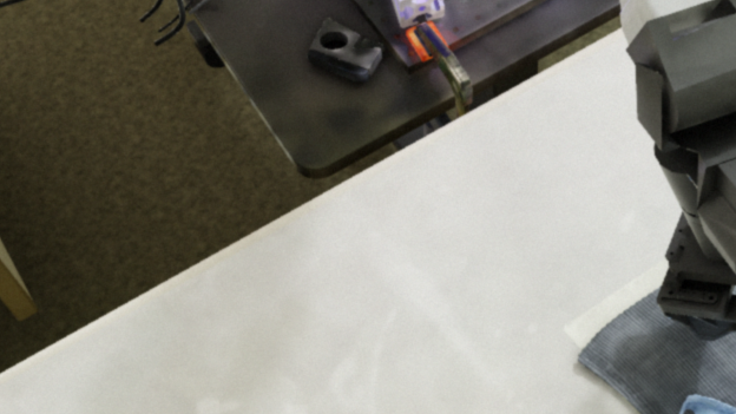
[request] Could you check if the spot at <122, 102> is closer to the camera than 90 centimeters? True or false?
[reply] False.
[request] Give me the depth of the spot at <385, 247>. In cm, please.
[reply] Its depth is about 103.1 centimeters.
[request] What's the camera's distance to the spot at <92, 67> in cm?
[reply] Approximately 212.7 centimeters.
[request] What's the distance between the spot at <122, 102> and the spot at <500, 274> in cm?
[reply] Looks like 122.3 centimeters.
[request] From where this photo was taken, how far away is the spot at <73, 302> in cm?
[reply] The camera is 189.6 centimeters from the spot at <73, 302>.
